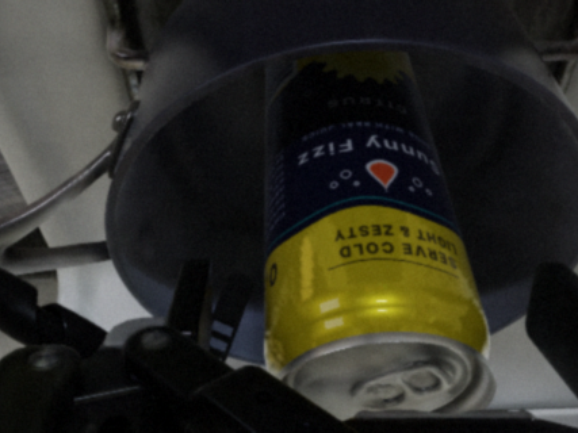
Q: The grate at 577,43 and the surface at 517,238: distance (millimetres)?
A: 84
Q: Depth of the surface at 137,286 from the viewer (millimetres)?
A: 223
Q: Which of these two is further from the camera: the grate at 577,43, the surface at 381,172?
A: grate at 577,43
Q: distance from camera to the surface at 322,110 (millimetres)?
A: 179
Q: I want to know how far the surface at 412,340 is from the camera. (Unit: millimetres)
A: 125
